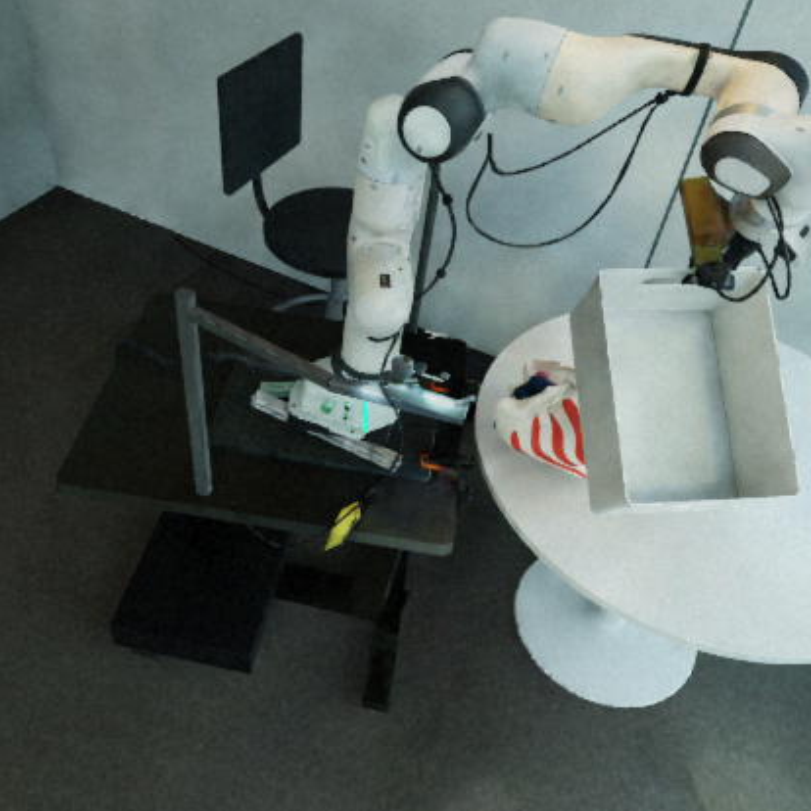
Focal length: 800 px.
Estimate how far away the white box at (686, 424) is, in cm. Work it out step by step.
Real span ≈ 38.6 cm
Endpoints: (669, 268), (696, 510)
Span in pixels = √((696 - 669)² + (510 - 268)²) = 244 px
Depth = focal length · real span / span in pixels = 800 · 38.6 / 244 = 126.6 cm
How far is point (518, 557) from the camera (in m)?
2.43
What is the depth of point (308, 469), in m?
1.58
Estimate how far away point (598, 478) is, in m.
1.28
